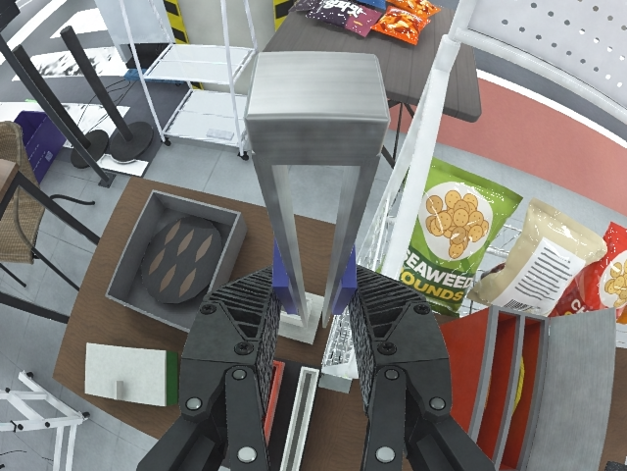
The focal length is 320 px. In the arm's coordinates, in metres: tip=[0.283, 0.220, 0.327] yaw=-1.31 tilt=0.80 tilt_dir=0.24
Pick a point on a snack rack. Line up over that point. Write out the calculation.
Snack rack: pixel (516, 49)
Where the gripper would land: (309, 331)
Offset right in the image ≈ 0.170 m
Offset up in the image ≈ 0.174 m
Image right, in the arm's axes = (cos(yaw), sin(yaw)) = (cos(-1.31), sin(-1.31)) = (0.258, -0.966)
Image up, in the arm's axes = (-sin(yaw), cos(yaw)) = (0.966, 0.258)
Move = offset right × image right + offset up × image up = 0.170 × (0.258, -0.966) + 0.174 × (0.966, 0.258) = (0.212, -0.119) m
Target = tip + move = (0.283, 0.220) + (0.212, -0.119) = (0.495, 0.101) m
Distance to move = √(0.212² + (-0.119)²) = 0.243 m
Already lined up (within 0.02 m)? 0.243 ≥ 0.02, so no
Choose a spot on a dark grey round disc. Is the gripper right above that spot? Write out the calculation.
Dark grey round disc: pixel (186, 268)
Where the gripper would land: (309, 331)
Offset right in the image ≈ -0.183 m
Offset up in the image ≈ 0.084 m
Image right, in the arm's axes = (cos(yaw), sin(yaw)) = (cos(-1.31), sin(-1.31)) = (0.258, -0.966)
Image up, in the arm's axes = (-sin(yaw), cos(yaw)) = (0.966, 0.258)
Move = offset right × image right + offset up × image up = -0.183 × (0.258, -0.966) + 0.084 × (0.966, 0.258) = (0.034, 0.198) m
Target = tip + move = (0.283, 0.220) + (0.034, 0.198) = (0.317, 0.418) m
Distance to move = √(0.034² + 0.198²) = 0.201 m
Lined up (within 0.02 m)? 0.201 ≥ 0.02, so no
